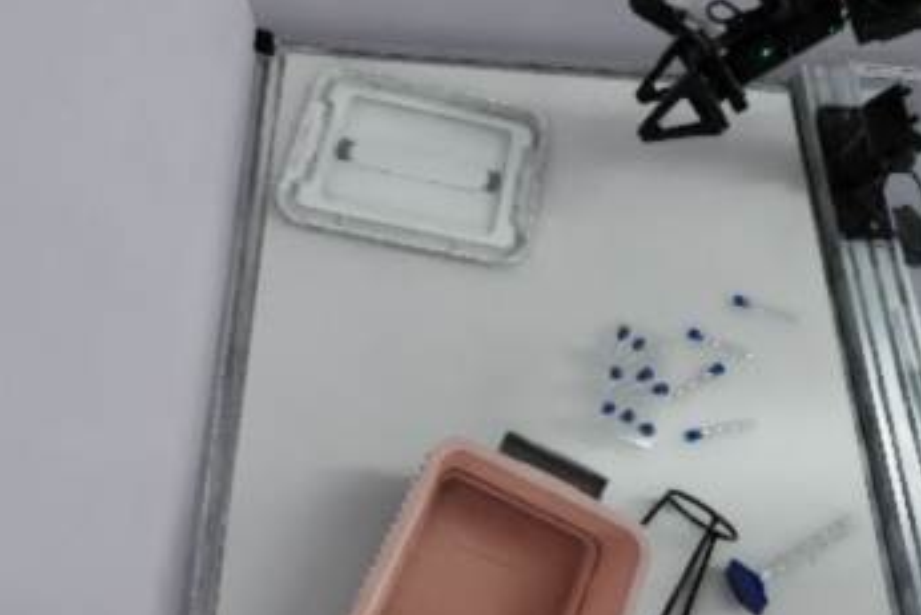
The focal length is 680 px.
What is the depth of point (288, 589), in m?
0.659
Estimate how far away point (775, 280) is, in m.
0.875
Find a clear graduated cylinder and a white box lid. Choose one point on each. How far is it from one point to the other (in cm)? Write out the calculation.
Clear graduated cylinder: pixel (797, 555), depth ≈ 72.4 cm
White box lid: pixel (389, 163), depth ≈ 83.9 cm
Gap in the image plane ≈ 62.8 cm
Depth gap = 83.9 − 72.4 = 11.5 cm
Distance = √(gap in the image plane² + depth gap²) = √(62.8² + 11.5²) = 63.8 cm
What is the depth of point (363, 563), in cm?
67.8
